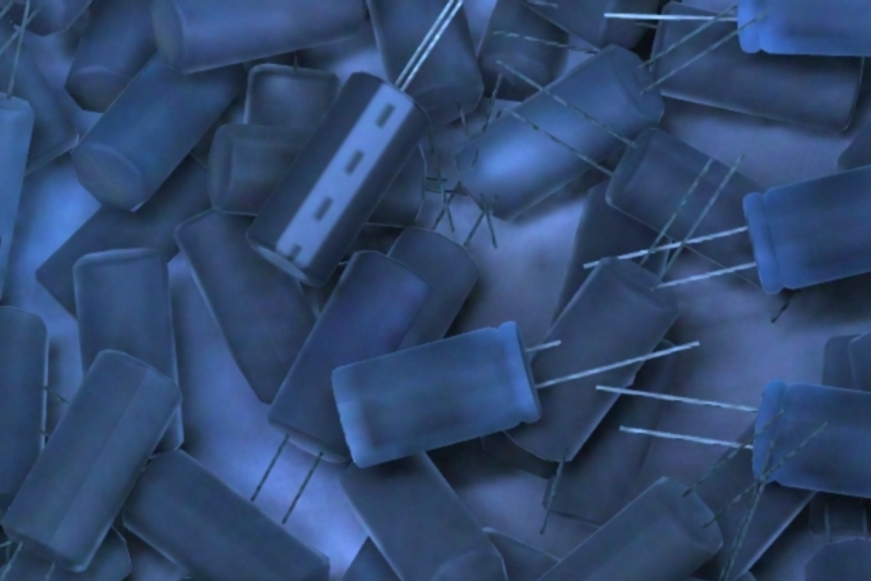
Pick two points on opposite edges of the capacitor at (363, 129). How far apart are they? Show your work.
Actual span ≈ 1.2 cm
Edges: (329, 107), (408, 159)
Span in the image = √((408 − 329)² + (159 − 107)²) = 95 px
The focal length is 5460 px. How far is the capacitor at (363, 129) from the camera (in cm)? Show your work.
Distance from the camera = focal length × actual span ÷ span in the image = 5460 × 1.2 ÷ 95 = 69.0 cm
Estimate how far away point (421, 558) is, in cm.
70.4
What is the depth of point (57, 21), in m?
0.732
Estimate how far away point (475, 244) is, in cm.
73.4
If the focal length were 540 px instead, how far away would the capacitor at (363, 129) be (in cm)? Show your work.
Distance from the camera = focal length × actual span ÷ span in the image = 540 × 1.2 ÷ 95 = 6.8 cm
